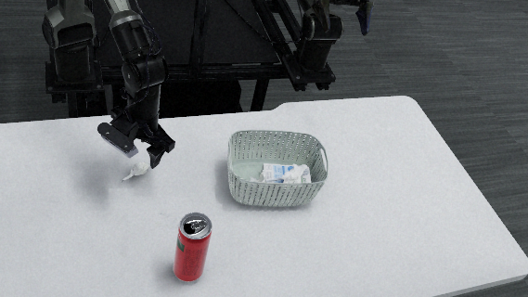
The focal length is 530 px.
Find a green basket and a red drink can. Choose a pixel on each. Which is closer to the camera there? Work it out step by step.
Green basket: pixel (238, 188), depth ~ 108.9 cm
Red drink can: pixel (191, 253), depth ~ 91.1 cm
Compare the depths: 91.1 < 108.9
Closer: red drink can
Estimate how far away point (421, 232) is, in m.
1.199
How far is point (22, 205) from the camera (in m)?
1.018
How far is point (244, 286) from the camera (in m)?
1.004
